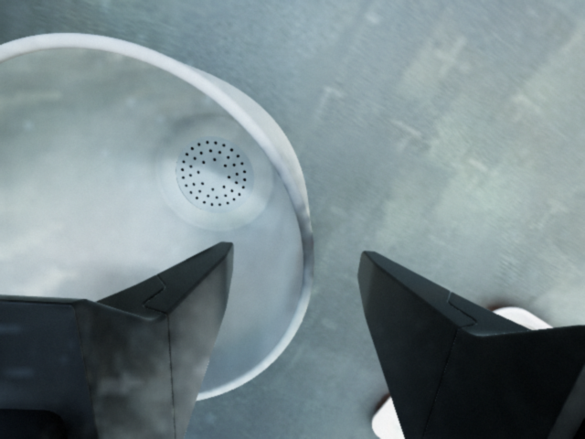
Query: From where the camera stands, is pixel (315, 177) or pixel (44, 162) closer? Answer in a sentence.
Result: In this photo, of pixel (315, 177) and pixel (44, 162), the one closer to the camera is pixel (44, 162).
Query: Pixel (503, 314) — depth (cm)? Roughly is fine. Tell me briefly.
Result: The picture puts pixel (503, 314) at a depth of 21 cm.
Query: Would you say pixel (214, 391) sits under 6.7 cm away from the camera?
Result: No.
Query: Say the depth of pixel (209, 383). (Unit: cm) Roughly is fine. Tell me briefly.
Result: The picture puts pixel (209, 383) at a depth of 12 cm.
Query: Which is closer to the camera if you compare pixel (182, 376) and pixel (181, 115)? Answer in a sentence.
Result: Out of pixel (182, 376) and pixel (181, 115), closest to the camera is pixel (182, 376).
